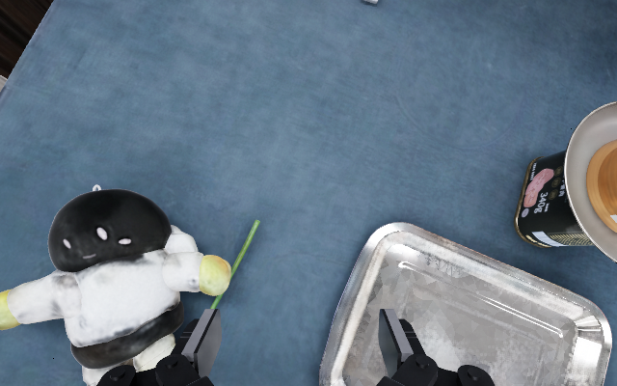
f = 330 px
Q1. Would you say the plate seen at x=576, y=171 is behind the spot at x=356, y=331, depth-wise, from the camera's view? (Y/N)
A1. N.

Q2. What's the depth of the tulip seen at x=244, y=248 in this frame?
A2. 307 mm.

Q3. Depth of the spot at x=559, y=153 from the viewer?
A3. 330 mm.

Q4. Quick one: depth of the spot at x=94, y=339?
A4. 241 mm.

